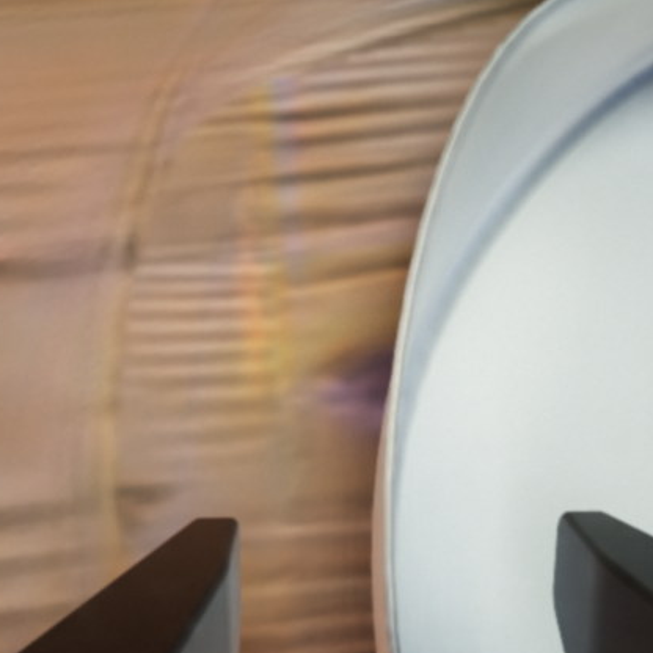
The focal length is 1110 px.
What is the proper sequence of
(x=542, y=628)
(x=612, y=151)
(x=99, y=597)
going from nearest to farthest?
1. (x=99, y=597)
2. (x=542, y=628)
3. (x=612, y=151)

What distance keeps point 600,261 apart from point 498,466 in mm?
37

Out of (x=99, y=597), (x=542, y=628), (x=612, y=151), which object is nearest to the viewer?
(x=99, y=597)

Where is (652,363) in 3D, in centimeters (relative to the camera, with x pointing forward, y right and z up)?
(16.7, 5.0, -0.6)

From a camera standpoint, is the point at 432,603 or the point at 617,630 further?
the point at 432,603

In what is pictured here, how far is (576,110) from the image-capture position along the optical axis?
17.1cm

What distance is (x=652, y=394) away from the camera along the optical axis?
0.542 ft

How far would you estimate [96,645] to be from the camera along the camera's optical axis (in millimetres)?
74

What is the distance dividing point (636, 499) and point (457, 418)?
0.095 ft

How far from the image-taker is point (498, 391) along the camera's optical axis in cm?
16.5

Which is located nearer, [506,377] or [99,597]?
[99,597]

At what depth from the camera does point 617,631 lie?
8.8 centimetres

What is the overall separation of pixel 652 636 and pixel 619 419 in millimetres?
85

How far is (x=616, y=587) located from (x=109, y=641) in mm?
40

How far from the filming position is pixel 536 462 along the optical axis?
162 mm

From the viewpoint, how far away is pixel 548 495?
0.16 m

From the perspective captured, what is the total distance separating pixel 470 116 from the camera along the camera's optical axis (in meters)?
0.13

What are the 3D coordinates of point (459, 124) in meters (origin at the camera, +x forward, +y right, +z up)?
(0.126, 0.015, 0.023)

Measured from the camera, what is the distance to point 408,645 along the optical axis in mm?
154

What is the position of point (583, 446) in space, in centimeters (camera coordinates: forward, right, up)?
(16.3, 3.8, -1.8)
